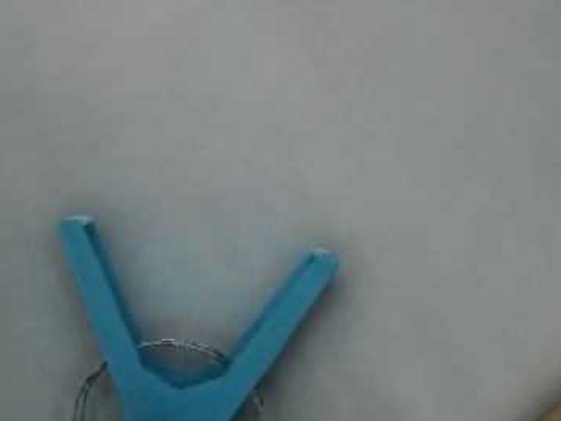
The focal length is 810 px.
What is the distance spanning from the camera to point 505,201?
0.831 ft

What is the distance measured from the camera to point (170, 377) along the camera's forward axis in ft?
0.800

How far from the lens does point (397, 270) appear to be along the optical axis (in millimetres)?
251

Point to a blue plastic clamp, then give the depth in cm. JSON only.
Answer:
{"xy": [155, 387], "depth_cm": 22.2}

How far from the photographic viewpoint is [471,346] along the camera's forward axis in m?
0.253

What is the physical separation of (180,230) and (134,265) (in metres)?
0.017

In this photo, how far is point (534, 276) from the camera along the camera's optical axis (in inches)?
10.02

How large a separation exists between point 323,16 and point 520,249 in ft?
0.305

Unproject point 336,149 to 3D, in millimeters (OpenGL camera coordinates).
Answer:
(17, 18, -248)

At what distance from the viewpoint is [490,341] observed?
254mm

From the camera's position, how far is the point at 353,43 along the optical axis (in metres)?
0.248

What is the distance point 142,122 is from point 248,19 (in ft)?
0.144

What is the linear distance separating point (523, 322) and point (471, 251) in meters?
0.028

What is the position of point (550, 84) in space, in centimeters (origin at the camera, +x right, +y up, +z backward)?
(8.1, 3.8, -25.4)

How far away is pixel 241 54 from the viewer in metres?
0.245
